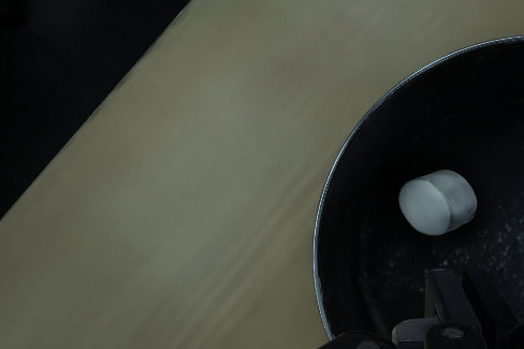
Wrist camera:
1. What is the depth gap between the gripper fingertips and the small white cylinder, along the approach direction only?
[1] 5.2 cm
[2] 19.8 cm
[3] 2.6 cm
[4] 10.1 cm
[4] 10.1 cm
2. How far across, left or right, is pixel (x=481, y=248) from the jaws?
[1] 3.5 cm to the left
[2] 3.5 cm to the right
[2] 3.5 cm to the right
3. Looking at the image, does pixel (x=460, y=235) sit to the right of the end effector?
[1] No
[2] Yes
[2] Yes
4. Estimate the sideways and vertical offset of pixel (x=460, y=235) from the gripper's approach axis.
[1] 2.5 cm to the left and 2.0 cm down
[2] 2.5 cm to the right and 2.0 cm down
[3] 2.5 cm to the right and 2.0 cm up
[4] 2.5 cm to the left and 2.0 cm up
[2] 2.5 cm to the right and 2.0 cm down
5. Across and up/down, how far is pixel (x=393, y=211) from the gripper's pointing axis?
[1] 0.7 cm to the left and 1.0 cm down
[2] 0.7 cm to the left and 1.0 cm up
[1] 0.7 cm to the left and 1.0 cm down
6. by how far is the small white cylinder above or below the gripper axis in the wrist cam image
0.6 cm up
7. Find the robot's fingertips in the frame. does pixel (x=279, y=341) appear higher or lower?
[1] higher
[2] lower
[2] lower
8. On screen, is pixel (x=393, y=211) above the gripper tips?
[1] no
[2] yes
[2] yes
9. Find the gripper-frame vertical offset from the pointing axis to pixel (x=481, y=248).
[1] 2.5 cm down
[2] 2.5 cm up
[1] 2.5 cm down
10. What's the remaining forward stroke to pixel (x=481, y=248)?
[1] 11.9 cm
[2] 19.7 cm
[1] 11.9 cm
